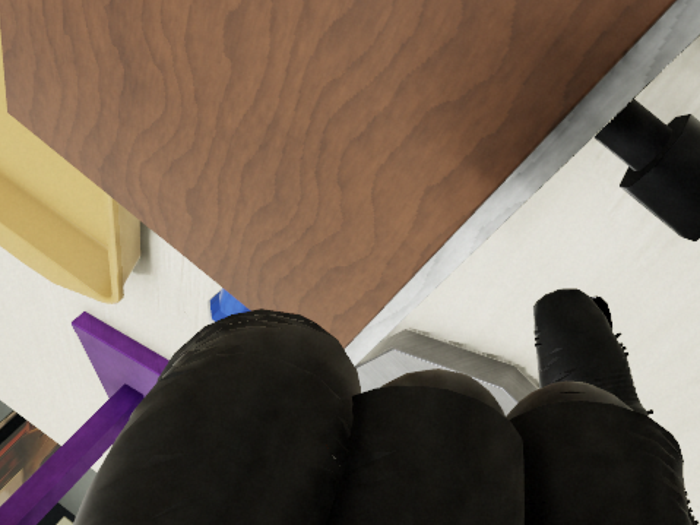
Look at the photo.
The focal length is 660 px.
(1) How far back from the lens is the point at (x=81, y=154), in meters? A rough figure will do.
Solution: 0.20 m
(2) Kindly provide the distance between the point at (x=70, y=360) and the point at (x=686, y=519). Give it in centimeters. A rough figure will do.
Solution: 70 cm
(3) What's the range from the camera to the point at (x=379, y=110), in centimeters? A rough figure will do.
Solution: 12 cm
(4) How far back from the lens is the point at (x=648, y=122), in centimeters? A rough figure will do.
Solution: 13 cm
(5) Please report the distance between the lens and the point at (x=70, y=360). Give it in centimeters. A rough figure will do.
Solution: 69 cm
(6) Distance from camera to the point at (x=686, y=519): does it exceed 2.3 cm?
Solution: Yes
